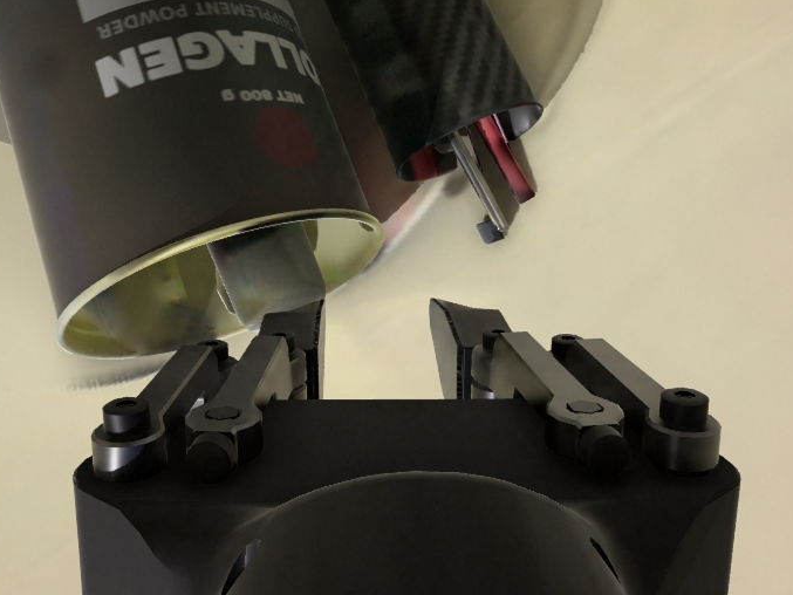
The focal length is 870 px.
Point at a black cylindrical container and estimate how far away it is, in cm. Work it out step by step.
Location: (401, 61)
Edges: (352, 63), (489, 5)
Size in pixels = sqrt((489 - 352)^2 + (63 - 5)^2) = 149 px
Physical size: about 6.3 cm
Depth = focal length * physical size / size in pixels = 870 * 6.3 / 149 = 36.8 cm
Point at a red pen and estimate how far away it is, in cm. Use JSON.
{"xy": [520, 185], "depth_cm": 38.9}
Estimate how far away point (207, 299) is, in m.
0.409
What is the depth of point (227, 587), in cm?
9.9
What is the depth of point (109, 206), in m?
0.295
